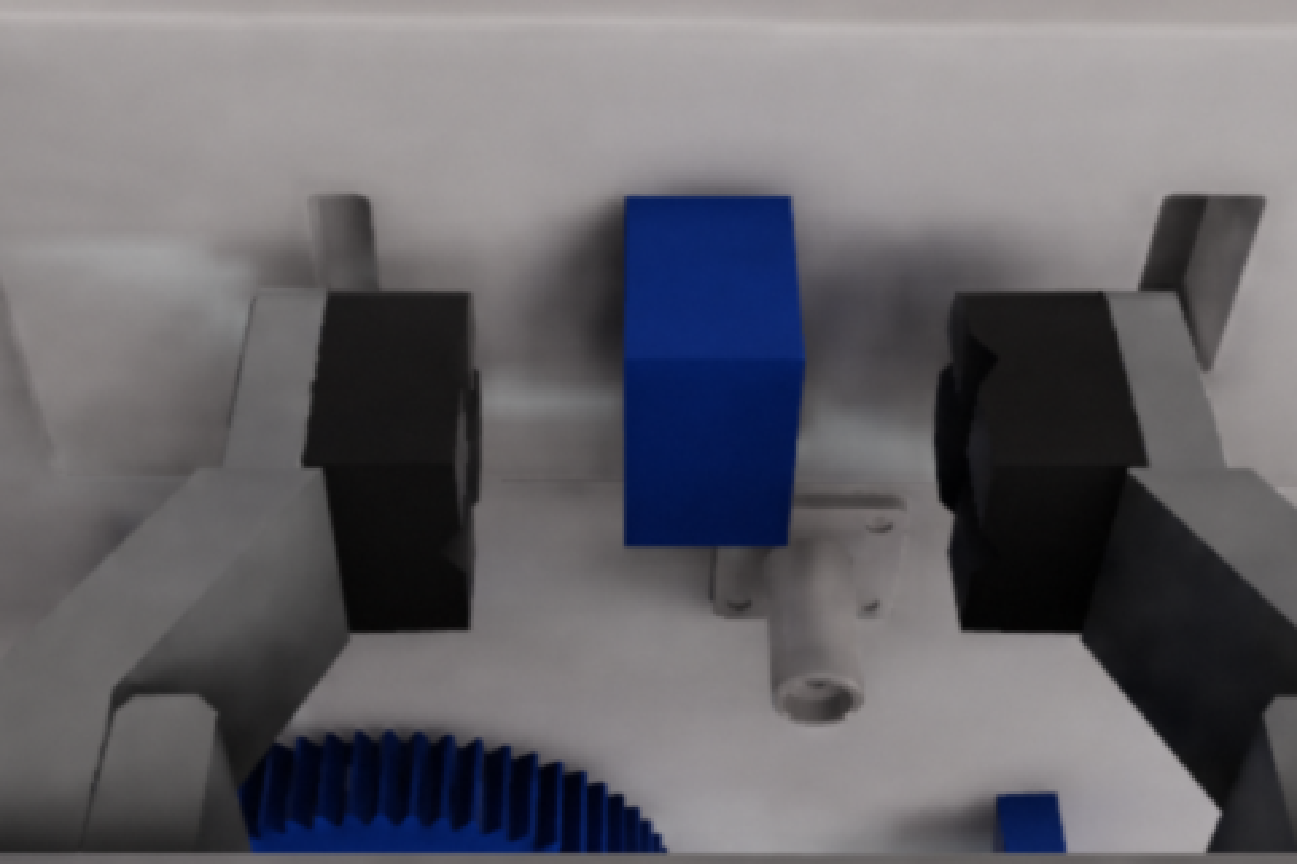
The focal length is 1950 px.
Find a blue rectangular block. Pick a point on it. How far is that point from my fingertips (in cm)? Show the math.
Where the fingertips would meet: at (709, 338), depth ≈ 13.9 cm
Blue rectangular block: at (709, 445), depth ≈ 13.7 cm
Forward = object depth − fingertip depth = 13.7 − 13.9 = -0.2 cm
Right of the fingertips ≈ 0.0 cm
Down from the fingertips ≈ 0.7 cm
Distance = √(forward² + right² + down²) = √((-0.2)² + 0.0² + 0.7²) = 0.7 cm
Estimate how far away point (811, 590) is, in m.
0.178
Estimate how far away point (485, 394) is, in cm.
15.9
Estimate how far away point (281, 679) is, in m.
0.124
